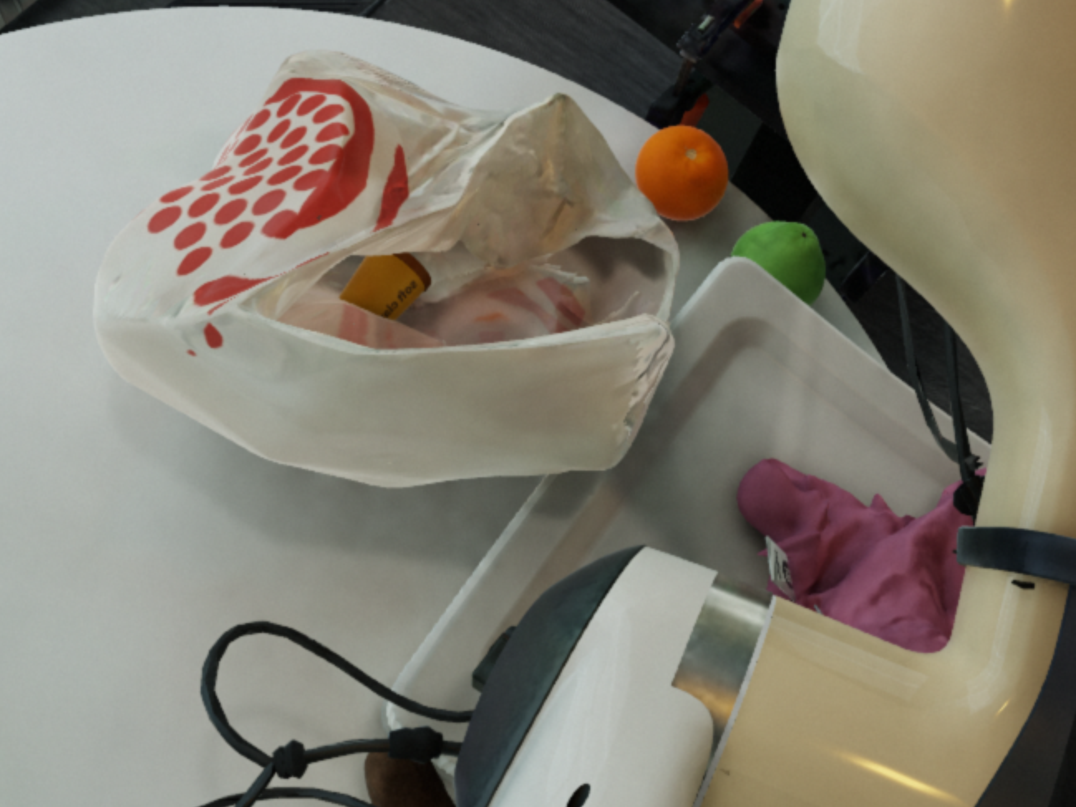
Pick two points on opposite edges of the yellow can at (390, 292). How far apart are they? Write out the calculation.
True span: about 4.2 cm
Endpoints: (356, 270), (409, 305)
Span in pixels = sqrt((409 - 356)^2 + (305 - 270)^2) = 64 px
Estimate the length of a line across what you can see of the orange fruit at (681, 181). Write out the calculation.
True span: about 7.2 cm
Endpoints: (681, 126), (681, 219)
Span in pixels = 219 - 126 = 93 px
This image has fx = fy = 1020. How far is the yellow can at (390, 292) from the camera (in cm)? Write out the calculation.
Depth = focal length * true span / span in pixels = 1020 * 4.2 / 64 = 66.9 cm
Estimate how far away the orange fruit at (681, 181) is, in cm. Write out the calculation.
Depth = focal length * true span / span in pixels = 1020 * 7.2 / 93 = 79.0 cm
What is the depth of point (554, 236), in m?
0.728
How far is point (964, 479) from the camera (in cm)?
38.3
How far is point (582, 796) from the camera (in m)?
0.270
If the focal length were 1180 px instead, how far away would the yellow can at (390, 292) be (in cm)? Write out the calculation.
Depth = focal length * true span / span in pixels = 1180 * 4.2 / 64 = 77.4 cm
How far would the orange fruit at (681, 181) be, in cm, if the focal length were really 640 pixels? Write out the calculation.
Depth = focal length * true span / span in pixels = 640 * 7.2 / 93 = 49.5 cm
